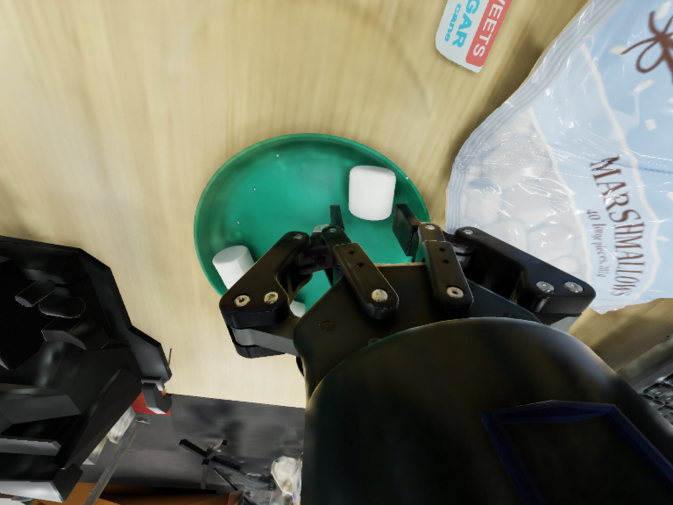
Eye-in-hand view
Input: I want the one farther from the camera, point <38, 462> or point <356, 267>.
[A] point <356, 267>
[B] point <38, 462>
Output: B
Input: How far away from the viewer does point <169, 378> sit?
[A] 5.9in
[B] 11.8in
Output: B
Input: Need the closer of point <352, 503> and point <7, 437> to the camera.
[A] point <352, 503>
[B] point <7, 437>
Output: A
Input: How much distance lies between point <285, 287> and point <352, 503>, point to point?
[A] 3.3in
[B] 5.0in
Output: A
